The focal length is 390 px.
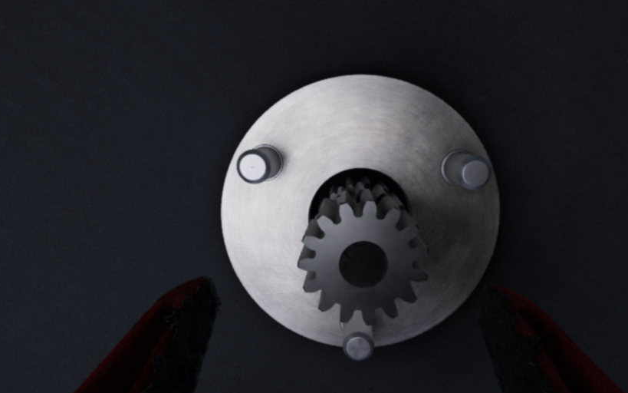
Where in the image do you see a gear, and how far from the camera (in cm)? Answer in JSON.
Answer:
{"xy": [395, 260], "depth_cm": 12.3}

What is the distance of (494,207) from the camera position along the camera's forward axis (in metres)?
0.185

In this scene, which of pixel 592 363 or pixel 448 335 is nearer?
pixel 592 363

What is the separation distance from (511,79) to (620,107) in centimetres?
5.6

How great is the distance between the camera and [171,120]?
20.0 centimetres

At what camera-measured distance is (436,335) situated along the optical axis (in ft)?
0.677

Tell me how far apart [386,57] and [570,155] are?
0.103m

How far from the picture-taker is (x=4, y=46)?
0.660ft

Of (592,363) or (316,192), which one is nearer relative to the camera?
(592,363)

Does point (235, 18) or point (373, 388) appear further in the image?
point (373, 388)

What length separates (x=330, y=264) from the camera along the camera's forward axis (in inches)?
4.93

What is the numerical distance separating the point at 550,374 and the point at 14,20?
252mm

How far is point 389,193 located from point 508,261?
2.87 inches

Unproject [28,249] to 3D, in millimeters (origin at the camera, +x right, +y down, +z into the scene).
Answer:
(-148, 28, 217)

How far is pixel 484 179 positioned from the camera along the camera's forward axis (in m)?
0.159

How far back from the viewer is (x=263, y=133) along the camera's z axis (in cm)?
18.9

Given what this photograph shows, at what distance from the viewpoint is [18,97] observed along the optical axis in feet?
0.671

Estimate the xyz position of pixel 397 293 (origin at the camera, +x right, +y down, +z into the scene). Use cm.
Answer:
(2.7, 3.2, 12.5)
